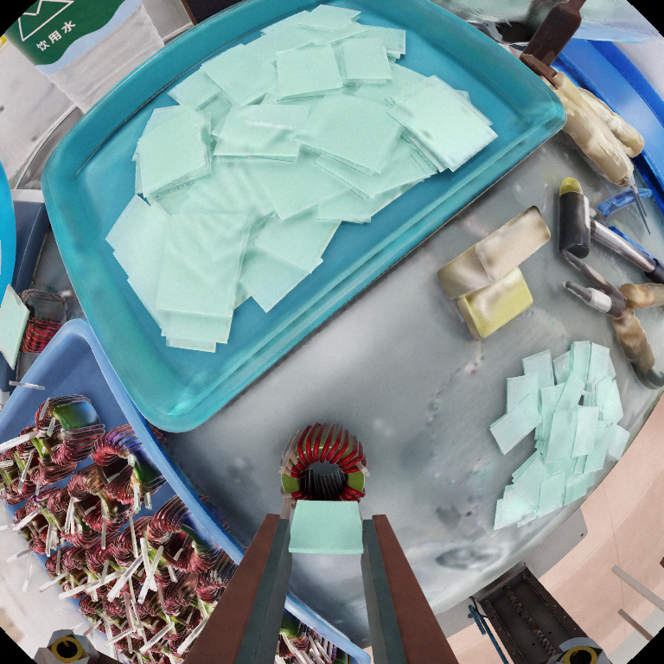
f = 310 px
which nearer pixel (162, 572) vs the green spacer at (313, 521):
the green spacer at (313, 521)
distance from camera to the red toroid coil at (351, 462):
130 mm
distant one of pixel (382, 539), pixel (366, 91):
pixel (366, 91)
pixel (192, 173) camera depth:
152 mm
